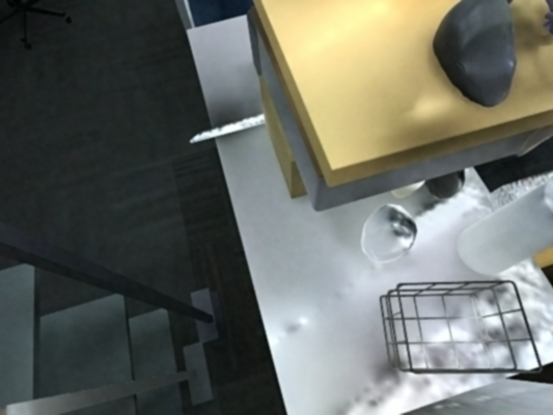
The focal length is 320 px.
In the comparison between the thin white strip at <228, 128> and pixel <506, 231>, the closer to the camera is pixel <506, 231>.
The distance between the lens and pixel <384, 70> is 34.2 cm.
In this image, the depth of pixel <525, 39> is roughly 35.3 cm.
The z-distance from the camera to pixel <325, 188> is 38.0 cm.
